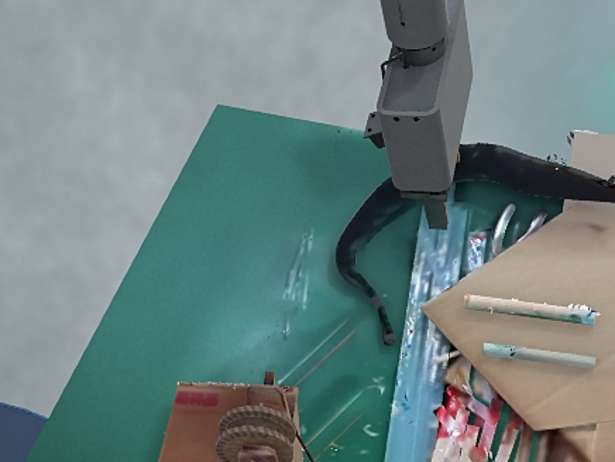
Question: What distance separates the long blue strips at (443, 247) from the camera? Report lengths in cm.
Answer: It's roughly 111.1cm from the lens.

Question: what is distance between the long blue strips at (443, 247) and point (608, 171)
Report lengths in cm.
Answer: approx 18.7cm

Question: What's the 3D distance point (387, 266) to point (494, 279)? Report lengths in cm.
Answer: 10.1cm

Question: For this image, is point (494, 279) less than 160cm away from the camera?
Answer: yes

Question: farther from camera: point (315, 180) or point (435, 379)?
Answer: Point (315, 180) is deeper.

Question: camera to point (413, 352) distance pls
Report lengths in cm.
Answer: I'd say 104.2cm.

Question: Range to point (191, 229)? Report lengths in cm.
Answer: I'd say 115.3cm.

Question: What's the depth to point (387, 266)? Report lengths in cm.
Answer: Somewhere near 110.8cm.

